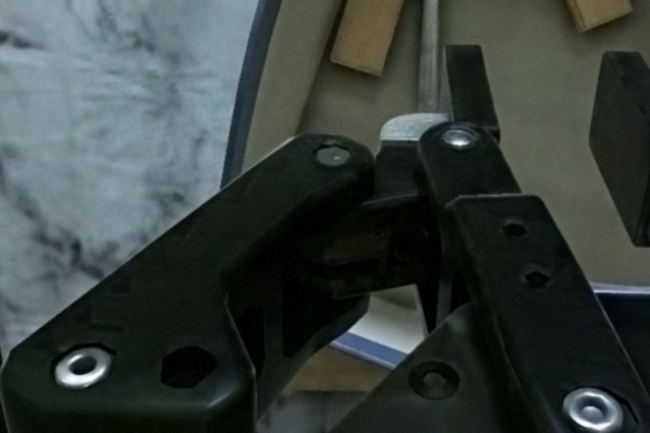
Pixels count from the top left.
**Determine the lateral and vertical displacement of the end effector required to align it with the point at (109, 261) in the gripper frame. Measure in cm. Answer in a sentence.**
Aligning the claw with the point at (109, 261) in the tool frame takes 16.6 centimetres left and 18.0 centimetres down.

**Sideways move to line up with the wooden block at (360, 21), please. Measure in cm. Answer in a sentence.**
The left/right displacement of the wooden block at (360, 21) relative to the tool tip is 4.2 centimetres left.

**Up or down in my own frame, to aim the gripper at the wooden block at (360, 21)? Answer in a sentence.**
In gripper coordinates, pointing straight at the wooden block at (360, 21) requires the gripper to move down.

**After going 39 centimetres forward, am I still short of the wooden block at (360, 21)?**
No

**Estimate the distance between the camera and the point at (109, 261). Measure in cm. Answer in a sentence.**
The estimated depth of the point at (109, 261) from the camera is 42.4 centimetres.

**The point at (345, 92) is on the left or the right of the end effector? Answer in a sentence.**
From the hand's current position, the point at (345, 92) is to the left.

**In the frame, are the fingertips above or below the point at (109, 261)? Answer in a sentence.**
The fingertips appear above the point at (109, 261) in the frame.

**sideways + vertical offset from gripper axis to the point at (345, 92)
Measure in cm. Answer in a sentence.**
To line the gripper up with the point at (345, 92) in its own frame, it should move 5.0 centimetres left and 10.8 centimetres down.

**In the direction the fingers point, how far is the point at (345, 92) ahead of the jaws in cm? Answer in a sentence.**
The forward offset of the point at (345, 92) from the gripper's fingertips along the approach axis is 23.2 centimetres.

